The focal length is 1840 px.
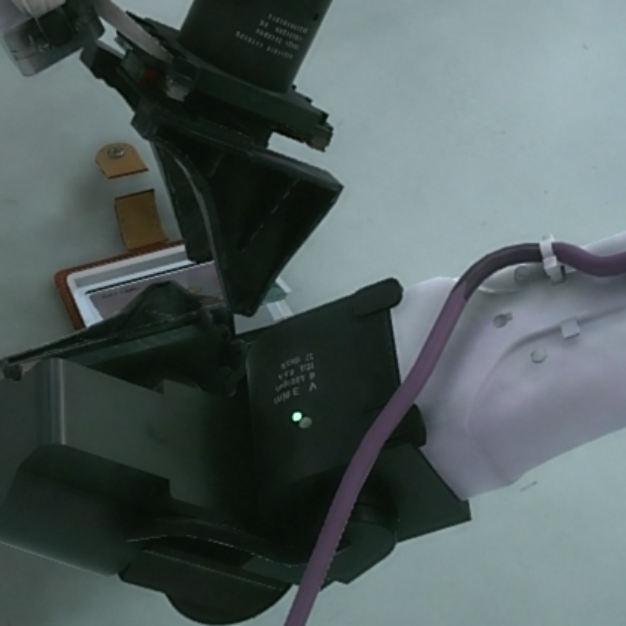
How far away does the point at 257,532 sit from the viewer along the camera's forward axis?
25.01 inches

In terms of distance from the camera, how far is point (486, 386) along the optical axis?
23.32 inches

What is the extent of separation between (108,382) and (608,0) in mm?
552

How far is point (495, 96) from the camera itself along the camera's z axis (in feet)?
3.377

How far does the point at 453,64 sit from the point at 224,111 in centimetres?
24.1

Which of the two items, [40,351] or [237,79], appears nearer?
[40,351]

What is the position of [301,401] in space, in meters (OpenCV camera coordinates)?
(-0.004, 0.030, 0.618)

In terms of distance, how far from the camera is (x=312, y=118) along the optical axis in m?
0.836

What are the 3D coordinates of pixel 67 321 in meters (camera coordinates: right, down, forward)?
(-0.121, 0.004, 0.909)

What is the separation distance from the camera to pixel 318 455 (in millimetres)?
603

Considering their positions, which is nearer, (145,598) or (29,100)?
(145,598)

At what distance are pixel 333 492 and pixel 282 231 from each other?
27.0 cm

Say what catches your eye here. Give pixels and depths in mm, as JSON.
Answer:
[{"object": "card holder", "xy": [143, 221], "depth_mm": 945}]

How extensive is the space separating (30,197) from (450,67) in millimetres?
250

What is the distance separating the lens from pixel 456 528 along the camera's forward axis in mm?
853

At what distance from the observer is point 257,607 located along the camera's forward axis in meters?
0.675

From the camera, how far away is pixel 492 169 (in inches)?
39.17

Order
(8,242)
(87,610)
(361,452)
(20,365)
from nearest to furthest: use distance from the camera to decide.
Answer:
(361,452)
(20,365)
(87,610)
(8,242)
